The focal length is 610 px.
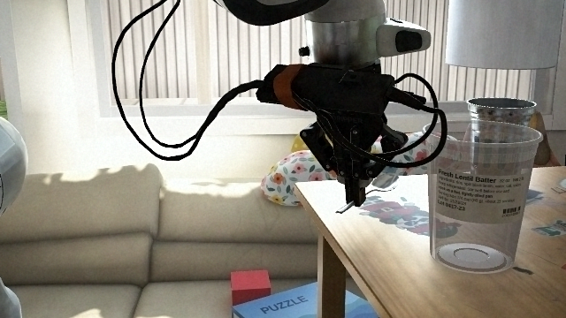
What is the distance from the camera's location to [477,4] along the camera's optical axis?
1.968m

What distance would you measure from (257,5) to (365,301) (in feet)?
3.601

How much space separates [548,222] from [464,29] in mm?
1392

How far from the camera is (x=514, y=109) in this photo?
2.725ft

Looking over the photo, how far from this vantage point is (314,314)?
1462 millimetres

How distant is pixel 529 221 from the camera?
75.8 centimetres

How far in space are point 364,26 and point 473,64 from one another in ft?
4.964

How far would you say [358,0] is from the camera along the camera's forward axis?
1.992 feet

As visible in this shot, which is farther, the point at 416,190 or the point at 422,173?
the point at 422,173

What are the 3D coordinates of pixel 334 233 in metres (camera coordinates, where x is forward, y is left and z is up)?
(0.721, -0.061, -0.089)

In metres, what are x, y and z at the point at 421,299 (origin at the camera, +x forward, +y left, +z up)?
(0.563, -0.128, -0.130)

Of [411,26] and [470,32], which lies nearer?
[411,26]

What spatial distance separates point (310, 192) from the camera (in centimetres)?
87.7

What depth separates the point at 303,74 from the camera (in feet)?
2.011

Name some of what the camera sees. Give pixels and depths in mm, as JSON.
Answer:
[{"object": "silver spoon", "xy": [381, 185], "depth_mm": 823}, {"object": "plastic cup", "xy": [463, 175], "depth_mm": 582}]

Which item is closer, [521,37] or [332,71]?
[332,71]

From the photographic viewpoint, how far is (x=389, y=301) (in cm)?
55.8

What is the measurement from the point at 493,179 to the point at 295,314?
3.180 ft
